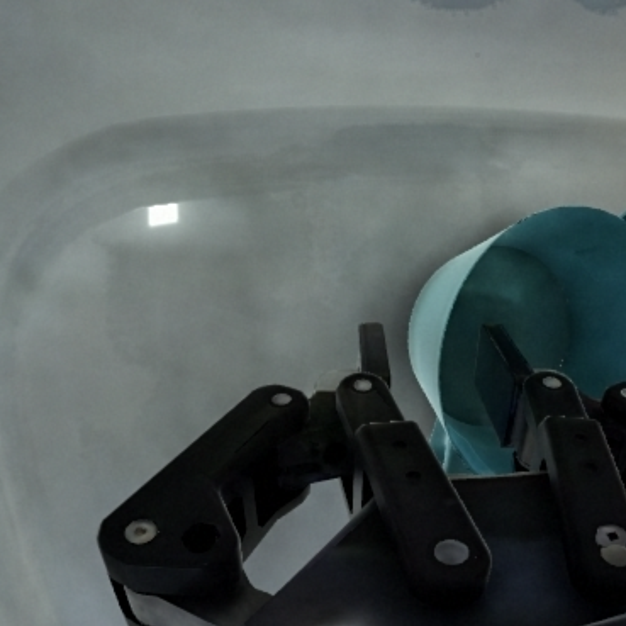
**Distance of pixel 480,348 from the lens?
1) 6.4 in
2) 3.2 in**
1

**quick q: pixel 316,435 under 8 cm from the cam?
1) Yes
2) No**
2

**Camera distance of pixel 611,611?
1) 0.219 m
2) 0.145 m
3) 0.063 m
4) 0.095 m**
3

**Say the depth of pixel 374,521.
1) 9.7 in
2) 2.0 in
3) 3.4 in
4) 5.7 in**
3

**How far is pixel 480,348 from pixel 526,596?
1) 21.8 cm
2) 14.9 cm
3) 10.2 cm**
3

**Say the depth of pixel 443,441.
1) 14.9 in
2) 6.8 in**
2

